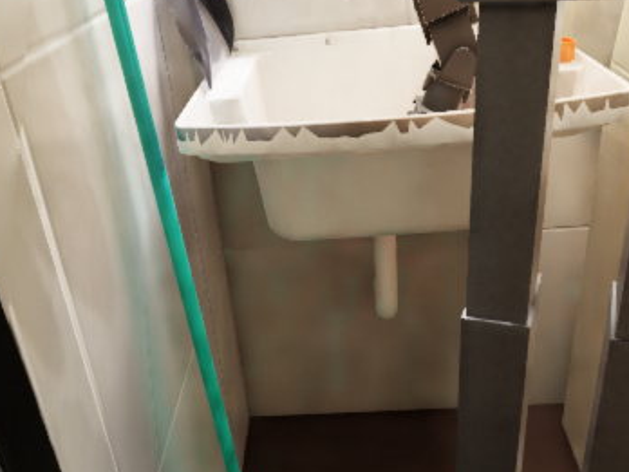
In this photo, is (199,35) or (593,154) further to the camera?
(593,154)

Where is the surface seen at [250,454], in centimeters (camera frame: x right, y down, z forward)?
(-14.6, 49.7, 151.5)

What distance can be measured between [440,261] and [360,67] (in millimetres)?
441

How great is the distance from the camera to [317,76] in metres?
1.248

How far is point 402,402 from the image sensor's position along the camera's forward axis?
1.604 m

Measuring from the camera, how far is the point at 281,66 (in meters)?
1.242

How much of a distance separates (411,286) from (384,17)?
55.5cm

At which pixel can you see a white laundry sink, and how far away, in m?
(317, 96), 1.262 m

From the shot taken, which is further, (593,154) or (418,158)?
(593,154)

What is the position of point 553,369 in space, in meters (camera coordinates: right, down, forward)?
(0.547, 0.307, 1.555)

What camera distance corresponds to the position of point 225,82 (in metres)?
1.058

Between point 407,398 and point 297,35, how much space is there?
865 millimetres

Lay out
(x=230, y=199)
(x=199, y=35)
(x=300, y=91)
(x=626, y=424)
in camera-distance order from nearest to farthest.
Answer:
(x=626, y=424) → (x=199, y=35) → (x=300, y=91) → (x=230, y=199)

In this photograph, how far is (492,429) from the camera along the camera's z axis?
50.1 centimetres

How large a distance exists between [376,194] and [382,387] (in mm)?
687

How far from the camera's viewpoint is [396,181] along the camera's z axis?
3.390ft

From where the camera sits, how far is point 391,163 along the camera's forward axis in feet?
3.337

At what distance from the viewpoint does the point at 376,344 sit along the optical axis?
153.0cm
